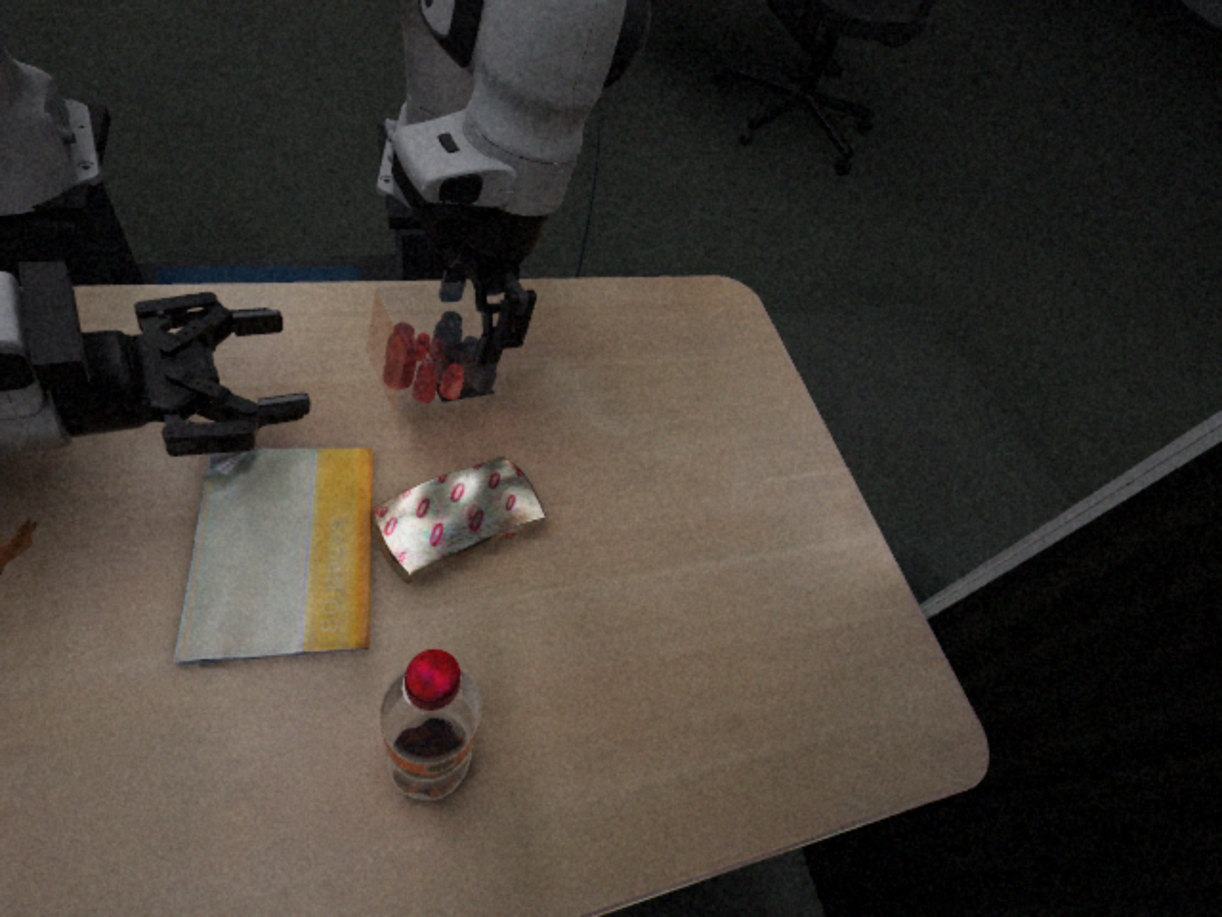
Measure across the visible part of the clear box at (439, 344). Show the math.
Physical size ≈ 11.3 cm
Edges: (429, 284), (449, 402)
Size in the image = √((449 − 429)² + (402 − 284)²) = 120 px
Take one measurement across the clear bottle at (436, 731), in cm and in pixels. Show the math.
Physical size ≈ 5.5 cm
Edges: (381, 731), (476, 731)
Size in the image = 476 − 381 = 95 px
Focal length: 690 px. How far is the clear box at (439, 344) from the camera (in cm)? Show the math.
Depth = focal length × physical size / size in the image = 690 × 11.3 / 120 = 65.0 cm
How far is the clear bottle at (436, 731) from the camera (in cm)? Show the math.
Depth = focal length × physical size / size in the image = 690 × 5.5 / 95 = 39.9 cm
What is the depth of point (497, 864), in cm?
53.8
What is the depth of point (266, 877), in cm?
50.1
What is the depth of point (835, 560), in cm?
77.2
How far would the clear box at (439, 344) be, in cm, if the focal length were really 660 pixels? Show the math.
Depth = focal length × physical size / size in the image = 660 × 11.3 / 120 = 62.2 cm
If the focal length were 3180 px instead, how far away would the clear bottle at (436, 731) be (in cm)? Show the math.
Depth = focal length × physical size / size in the image = 3180 × 5.5 / 95 = 184.1 cm
